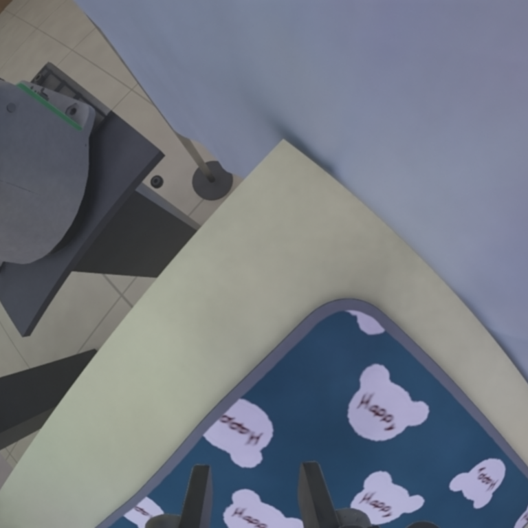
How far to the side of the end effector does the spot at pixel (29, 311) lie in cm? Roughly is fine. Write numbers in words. Left twenty-two centimetres
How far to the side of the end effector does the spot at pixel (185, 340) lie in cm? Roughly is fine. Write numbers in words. Left five centimetres
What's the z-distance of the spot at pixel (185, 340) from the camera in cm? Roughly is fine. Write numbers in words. Twenty-three centimetres
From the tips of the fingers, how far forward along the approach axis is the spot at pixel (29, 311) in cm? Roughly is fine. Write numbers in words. Fifteen centimetres
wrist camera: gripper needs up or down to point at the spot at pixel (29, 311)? Up
